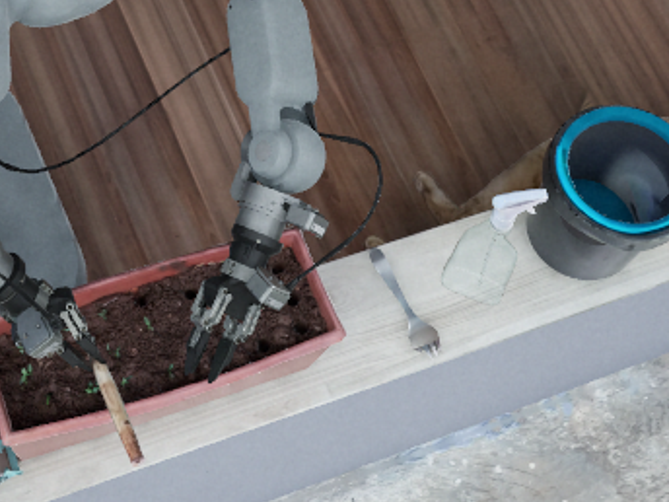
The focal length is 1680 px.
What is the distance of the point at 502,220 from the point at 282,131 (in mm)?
422

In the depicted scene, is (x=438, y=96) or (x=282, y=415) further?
(x=438, y=96)

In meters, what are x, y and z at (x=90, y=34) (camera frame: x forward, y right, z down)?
(3.326, -0.485, -0.431)

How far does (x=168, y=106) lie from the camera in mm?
3272

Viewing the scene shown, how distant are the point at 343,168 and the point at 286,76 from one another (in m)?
1.133

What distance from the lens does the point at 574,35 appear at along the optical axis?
3.491 meters

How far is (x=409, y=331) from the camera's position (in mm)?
2546

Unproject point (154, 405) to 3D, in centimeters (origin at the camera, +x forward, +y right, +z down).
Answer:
(227.3, -24.3, 20.9)

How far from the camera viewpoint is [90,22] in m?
3.340

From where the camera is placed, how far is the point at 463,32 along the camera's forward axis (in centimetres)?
345.6

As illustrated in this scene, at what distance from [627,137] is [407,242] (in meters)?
0.373

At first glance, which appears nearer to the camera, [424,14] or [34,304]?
[34,304]

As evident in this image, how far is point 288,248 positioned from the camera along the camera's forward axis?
2.429 meters

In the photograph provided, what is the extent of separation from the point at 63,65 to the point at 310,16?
1.687ft

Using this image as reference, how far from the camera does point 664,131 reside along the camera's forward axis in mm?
2547

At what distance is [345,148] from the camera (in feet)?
10.773

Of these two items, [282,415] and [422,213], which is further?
[422,213]

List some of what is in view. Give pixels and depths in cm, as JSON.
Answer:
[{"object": "clear spray bottle", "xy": [485, 253], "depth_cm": 247.1}, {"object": "wooden stick", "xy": [123, 421], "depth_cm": 203.0}, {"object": "terracotta planter", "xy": [294, 357], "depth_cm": 233.8}, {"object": "steel fork", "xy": [421, 333], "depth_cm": 254.0}, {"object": "dark round container", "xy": [594, 181], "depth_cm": 269.7}]
